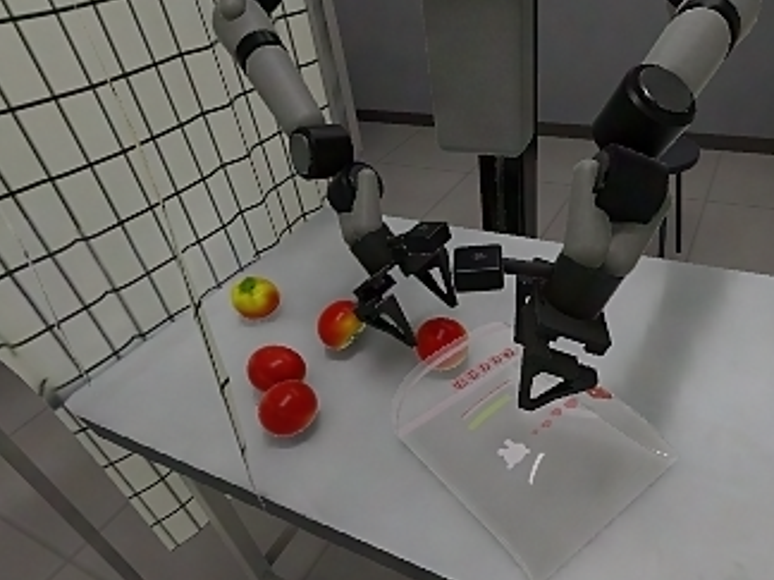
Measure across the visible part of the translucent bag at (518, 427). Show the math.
True span: about 25.7 cm
Edges: (444, 346), (608, 524)
Span in the image = sqrt((608 - 444)^2 + (524 - 346)^2) = 242 px
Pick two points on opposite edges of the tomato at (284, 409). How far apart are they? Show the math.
True span: about 6.9 cm
Edges: (260, 421), (315, 394)
Span in the image = sqrt((315 - 260)^2 + (421 - 394)^2) = 61 px
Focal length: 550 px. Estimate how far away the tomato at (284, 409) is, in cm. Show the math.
Depth = focal length * true span / span in the image = 550 * 6.9 / 61 = 62.2 cm
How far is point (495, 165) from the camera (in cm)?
114.5
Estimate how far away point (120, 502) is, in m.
1.533
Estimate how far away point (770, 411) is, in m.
0.634
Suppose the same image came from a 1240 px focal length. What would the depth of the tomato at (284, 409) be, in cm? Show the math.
Depth = focal length * true span / span in the image = 1240 * 6.9 / 61 = 140.3 cm
